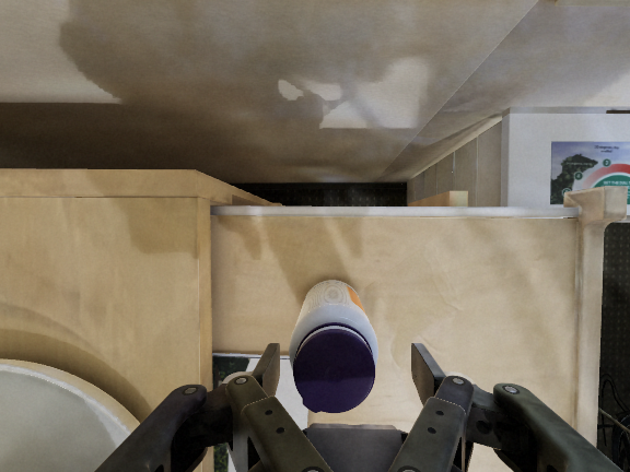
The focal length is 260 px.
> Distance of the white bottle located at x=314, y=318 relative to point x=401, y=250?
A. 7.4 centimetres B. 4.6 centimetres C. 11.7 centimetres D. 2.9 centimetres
C
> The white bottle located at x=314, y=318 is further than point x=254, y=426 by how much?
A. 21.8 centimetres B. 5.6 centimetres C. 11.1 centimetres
B
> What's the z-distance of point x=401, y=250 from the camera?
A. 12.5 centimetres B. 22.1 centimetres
B
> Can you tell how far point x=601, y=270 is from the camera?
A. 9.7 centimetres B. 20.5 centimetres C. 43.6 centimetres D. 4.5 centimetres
B
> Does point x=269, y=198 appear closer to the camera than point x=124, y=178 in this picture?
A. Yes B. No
B
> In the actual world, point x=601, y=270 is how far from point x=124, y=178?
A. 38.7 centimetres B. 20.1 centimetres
A
